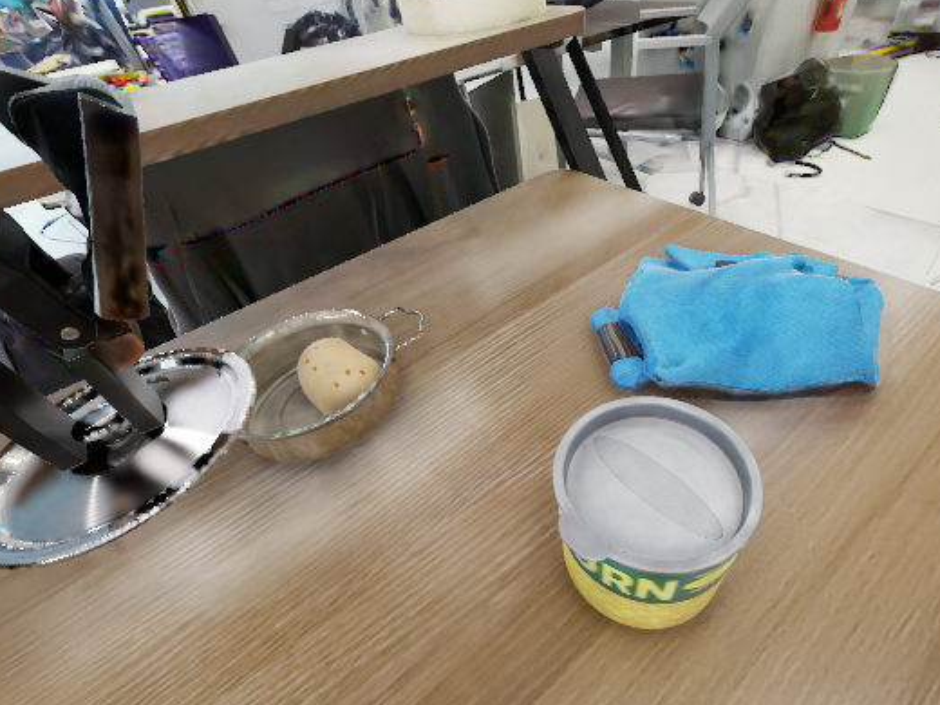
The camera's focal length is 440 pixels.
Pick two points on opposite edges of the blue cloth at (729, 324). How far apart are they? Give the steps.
True size ≈ 16.0 cm
Edges: (591, 316), (878, 333)
Apparent size = √((878 - 591)² + (333 - 316)²) = 288 px
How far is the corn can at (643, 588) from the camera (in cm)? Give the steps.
True size ≈ 5.0 cm
Edges: (573, 582), (713, 594)
Apparent size = √((713 - 573)² + (594 - 582)²) = 141 px
Distance from the camera = focal length × true size / apparent size = 440 × 5.0 / 141 = 15.6 cm
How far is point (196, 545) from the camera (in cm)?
20.6
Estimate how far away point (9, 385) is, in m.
0.140
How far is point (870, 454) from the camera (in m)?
0.204
